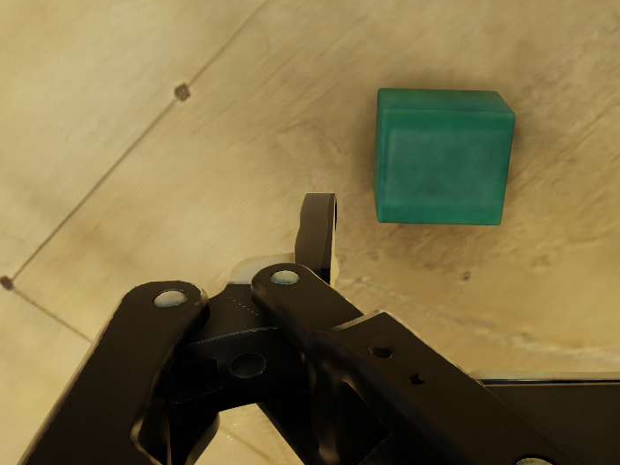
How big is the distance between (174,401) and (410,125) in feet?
0.39

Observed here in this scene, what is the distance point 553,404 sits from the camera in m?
0.09

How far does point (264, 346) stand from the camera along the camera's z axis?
0.377 ft

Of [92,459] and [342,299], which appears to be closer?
[92,459]

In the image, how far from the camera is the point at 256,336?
0.11 m

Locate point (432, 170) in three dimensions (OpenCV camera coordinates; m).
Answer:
(0.037, -0.019, 0.208)

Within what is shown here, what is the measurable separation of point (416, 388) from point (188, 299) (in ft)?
0.14

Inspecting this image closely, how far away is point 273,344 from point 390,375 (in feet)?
0.11

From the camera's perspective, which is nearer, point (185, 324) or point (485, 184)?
point (185, 324)

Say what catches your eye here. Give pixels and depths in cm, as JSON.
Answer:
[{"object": "green block", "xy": [469, 144], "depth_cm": 20.4}]

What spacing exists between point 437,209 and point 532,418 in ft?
0.43

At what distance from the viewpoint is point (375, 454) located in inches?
3.29

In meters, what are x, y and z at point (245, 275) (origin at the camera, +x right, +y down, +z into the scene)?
(-0.012, 0.008, 0.129)

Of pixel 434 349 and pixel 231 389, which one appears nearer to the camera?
pixel 434 349

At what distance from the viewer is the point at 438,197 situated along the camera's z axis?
212mm

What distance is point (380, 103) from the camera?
0.689 feet

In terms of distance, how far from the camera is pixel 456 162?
0.21m

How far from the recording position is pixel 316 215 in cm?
14.5
